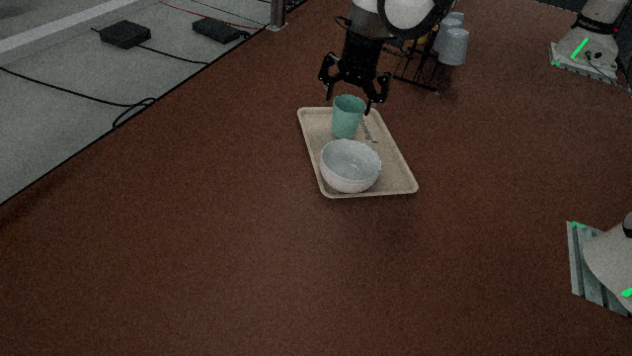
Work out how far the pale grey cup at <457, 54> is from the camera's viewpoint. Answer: roughly 102.1 cm
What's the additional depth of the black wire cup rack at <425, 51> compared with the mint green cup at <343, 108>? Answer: roughly 16.5 cm
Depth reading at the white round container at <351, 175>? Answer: roughly 76.4 cm
